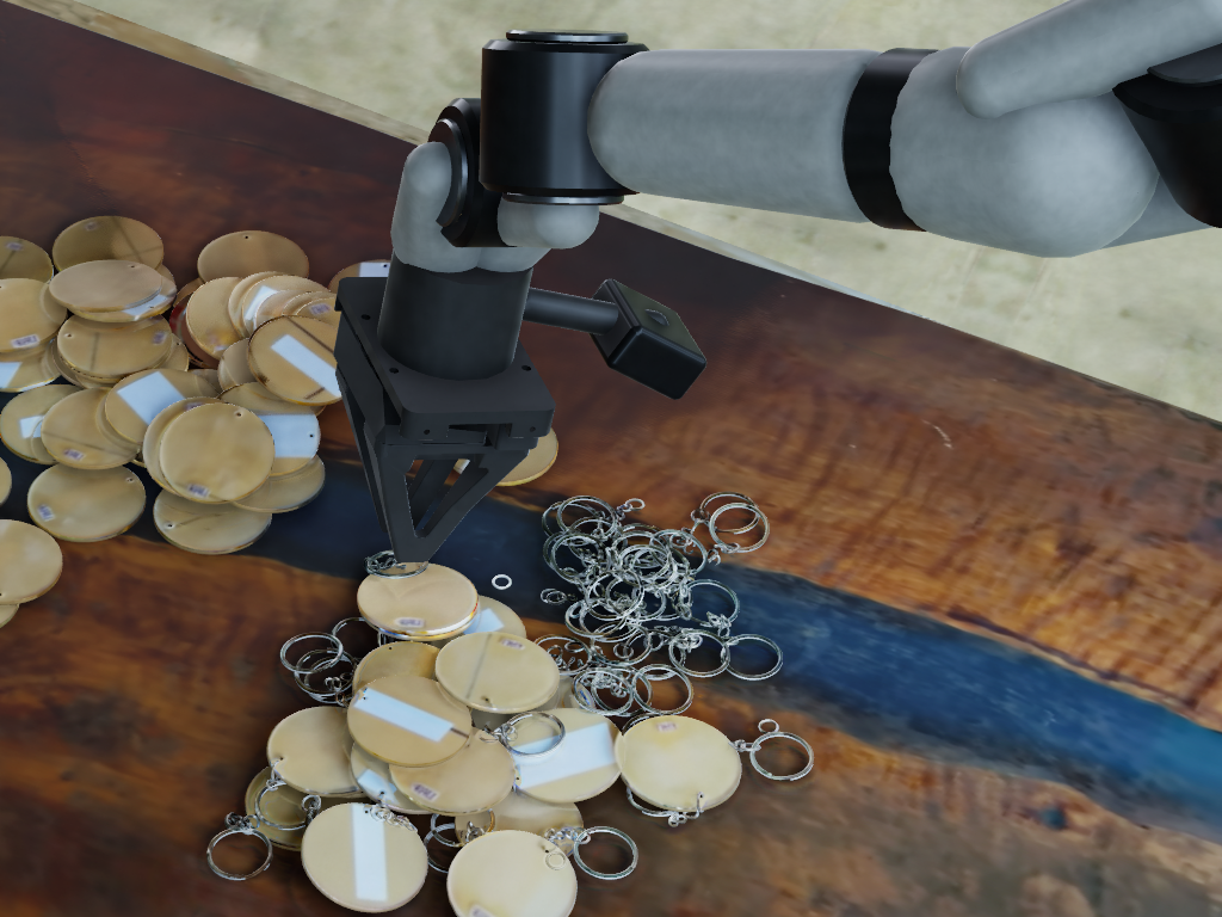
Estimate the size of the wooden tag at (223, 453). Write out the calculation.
True size ~ 5.0 cm
Edge pixels: (159, 453), (275, 453)
Size in the image = 275 - 159 = 116 px
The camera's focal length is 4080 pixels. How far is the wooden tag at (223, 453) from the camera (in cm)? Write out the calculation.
Depth = focal length * true size / size in the image = 4080 * 5.0 / 116 = 175.9 cm
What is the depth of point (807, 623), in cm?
173.0
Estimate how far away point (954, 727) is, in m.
1.689
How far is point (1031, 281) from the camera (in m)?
3.085
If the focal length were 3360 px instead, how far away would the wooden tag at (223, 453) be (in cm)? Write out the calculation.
Depth = focal length * true size / size in the image = 3360 * 5.0 / 116 = 144.8 cm
